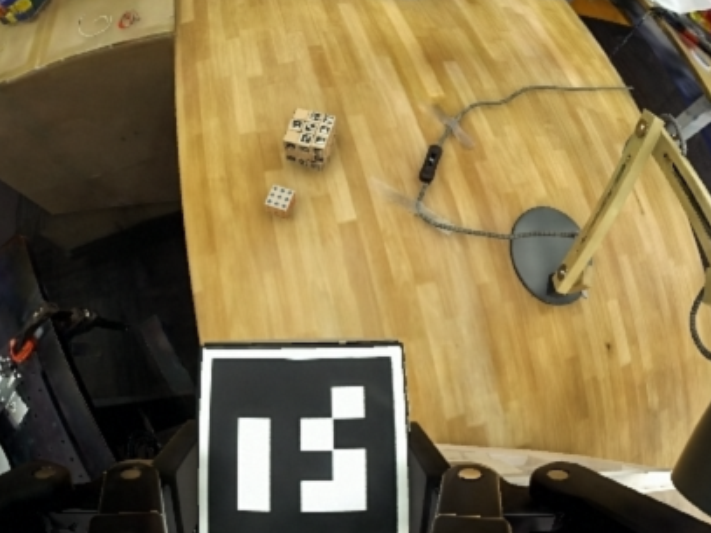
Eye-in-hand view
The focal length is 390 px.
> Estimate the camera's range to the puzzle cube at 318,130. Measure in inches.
around 19.2 in
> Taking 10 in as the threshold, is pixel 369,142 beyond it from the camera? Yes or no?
yes
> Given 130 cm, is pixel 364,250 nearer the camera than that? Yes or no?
yes
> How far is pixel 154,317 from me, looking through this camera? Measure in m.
around 1.100 m
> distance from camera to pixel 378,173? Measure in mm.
around 541 mm
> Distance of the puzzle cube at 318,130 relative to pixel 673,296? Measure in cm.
around 65.8 cm
